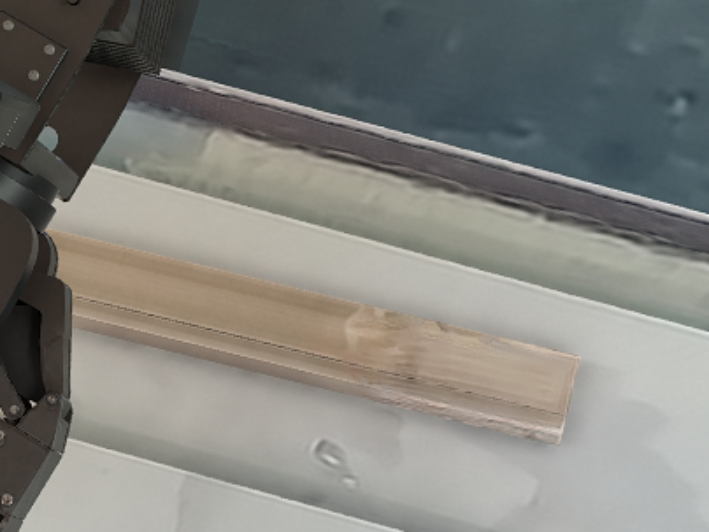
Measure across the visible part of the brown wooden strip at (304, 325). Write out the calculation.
True size ~ 4.0 cm
Opposite edges: (291, 380), (313, 291)
Size in pixels = sqrt((313 - 291)**2 + (380 - 291)**2) = 92 px
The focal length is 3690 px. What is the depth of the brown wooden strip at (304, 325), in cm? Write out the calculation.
Depth = focal length * true size / size in pixels = 3690 * 4.0 / 92 = 160.4 cm
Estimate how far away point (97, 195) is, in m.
1.67
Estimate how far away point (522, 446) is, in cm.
161.7
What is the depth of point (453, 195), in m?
1.68
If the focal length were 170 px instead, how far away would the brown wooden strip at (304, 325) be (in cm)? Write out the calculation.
Depth = focal length * true size / size in pixels = 170 * 4.0 / 92 = 7.4 cm
